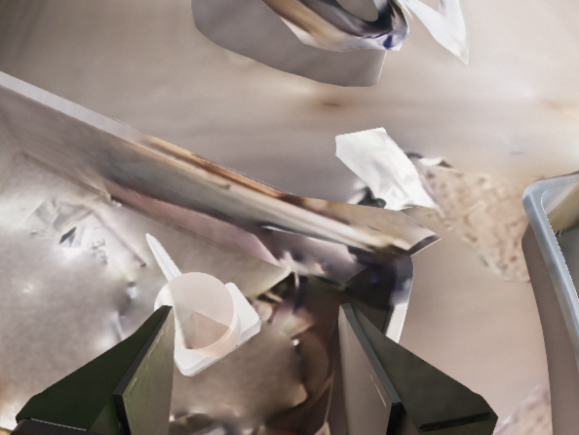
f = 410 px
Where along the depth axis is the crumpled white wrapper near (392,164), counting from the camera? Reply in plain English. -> Approximately 0.334 m.
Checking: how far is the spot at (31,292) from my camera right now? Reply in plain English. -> 0.276 m.
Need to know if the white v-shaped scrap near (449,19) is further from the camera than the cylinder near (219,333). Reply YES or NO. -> YES
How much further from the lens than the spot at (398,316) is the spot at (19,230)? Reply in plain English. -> I'd say 0.054 m.
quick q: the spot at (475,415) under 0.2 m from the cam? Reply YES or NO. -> YES
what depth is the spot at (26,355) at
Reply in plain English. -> Maybe 0.257 m.
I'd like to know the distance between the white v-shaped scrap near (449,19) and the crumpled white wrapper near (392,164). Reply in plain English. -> About 0.275 m, straight-line.
